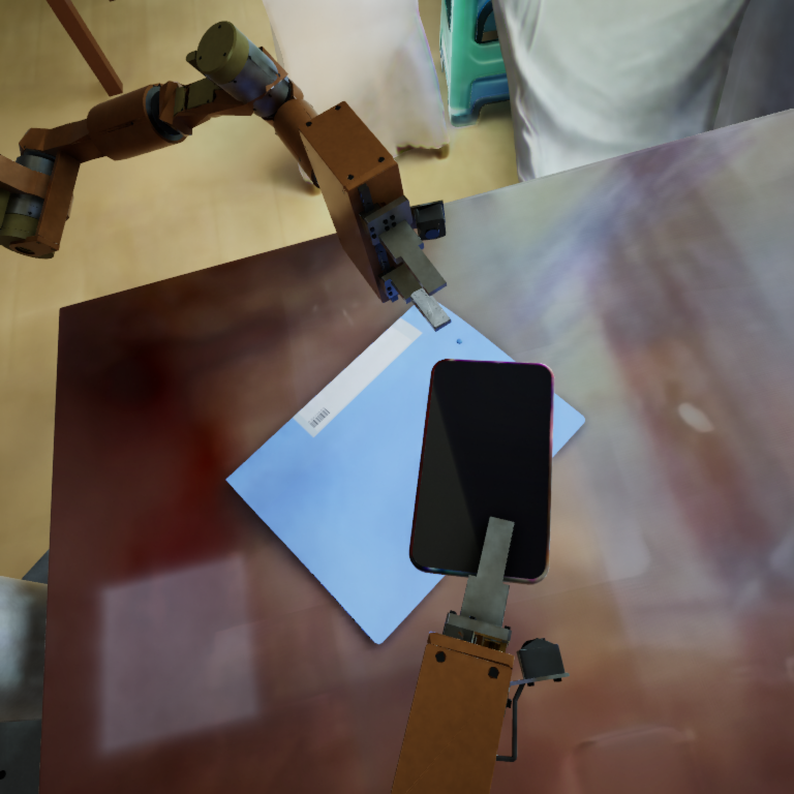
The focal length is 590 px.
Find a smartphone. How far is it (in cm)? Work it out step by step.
Pixel: (455, 502)
Edge pixels: (419, 460), (551, 476)
Size in pixels = √((551 − 419)² + (476 − 460)²) = 133 px
Actual size ≈ 9.0 cm
Distance = focal length × actual size ÷ size in pixels = 590 × 9.0 ÷ 133 = 39.9 cm
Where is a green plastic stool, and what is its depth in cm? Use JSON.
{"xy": [465, 49], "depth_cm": 168.5}
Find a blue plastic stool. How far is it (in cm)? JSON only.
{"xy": [475, 118], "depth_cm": 187.7}
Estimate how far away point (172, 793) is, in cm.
54.0
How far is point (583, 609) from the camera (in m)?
0.556
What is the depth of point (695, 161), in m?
0.758
